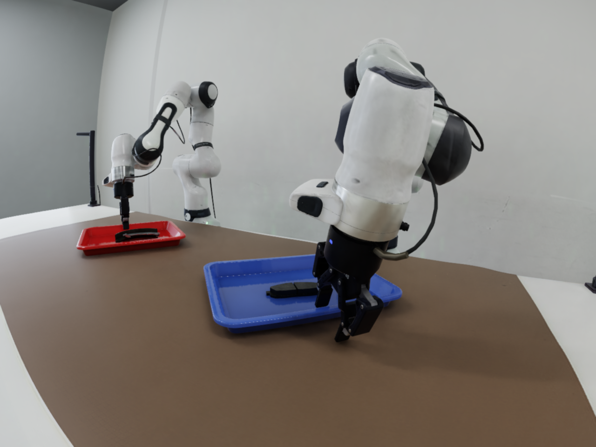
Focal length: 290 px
Q1. The point at x=404, y=152 is how far from the red tray near x=103, y=239?
Options: 1464mm | 583mm | 924mm | 368mm
A1. 924mm

Q2. Check whether the distance from the camera to the red tray near x=103, y=239 is below 500mm.
Options: Yes | No
A2. No

Q3. How far is it from the point at x=529, y=354 over to the point at x=63, y=312?
Options: 1669mm | 353mm | 768mm | 163mm
A3. 768mm

Q4. Is the point at x=399, y=221 nearer the camera than the point at x=404, y=152, or is it the reverse?
Options: the point at x=399, y=221 | the point at x=404, y=152
A4. the point at x=404, y=152

Q5. Between the point at x=399, y=221 and the point at x=350, y=260, how far is it?
Options: 166mm | 70mm | 257mm | 108mm
A5. 70mm

Q6. Seen from the camera, which is farther off, the point at x=350, y=260 or the point at x=182, y=229?
Options: the point at x=182, y=229 | the point at x=350, y=260
A6. the point at x=182, y=229

